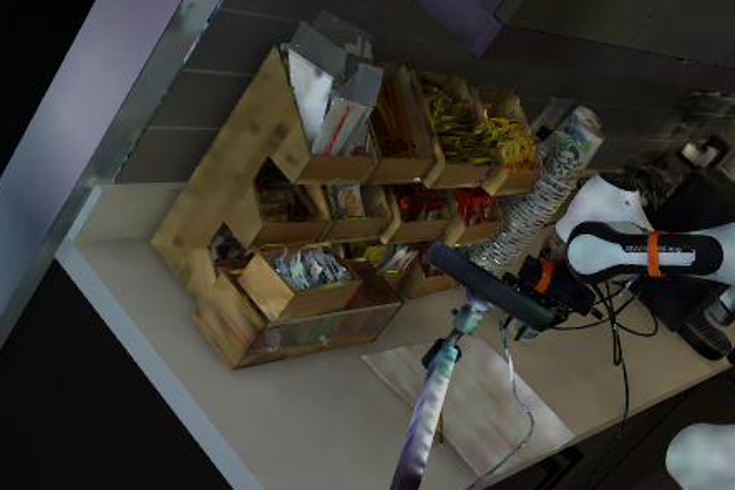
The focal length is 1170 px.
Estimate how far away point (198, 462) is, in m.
1.62
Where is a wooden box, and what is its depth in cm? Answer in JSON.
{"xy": [314, 333], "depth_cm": 180.5}
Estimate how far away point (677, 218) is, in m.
2.82
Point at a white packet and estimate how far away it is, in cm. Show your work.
Location: (335, 120)
Edge pixels: (318, 154), (366, 76)
Size in pixels = sqrt((366 - 318)**2 + (154 - 76)**2) = 92 px
Real size ~ 13.3 cm
Distance = focal length * real size / size in pixels = 1170 * 13.3 / 92 = 169.1 cm
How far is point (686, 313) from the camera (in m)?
2.84
